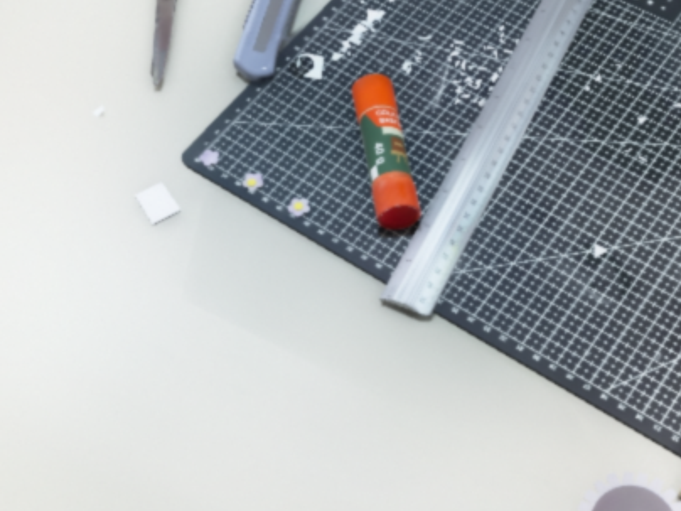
distance from camera to the lavender utility knife seen at column 246, row 58?
28.9 in

Is point column 29, row 36 further away from the camera than the orange glue stick seen at column 398, row 209? Return a boolean.
true

Please report the distance between the lens and the silver ruler seen at column 432, row 255.
25.8 in

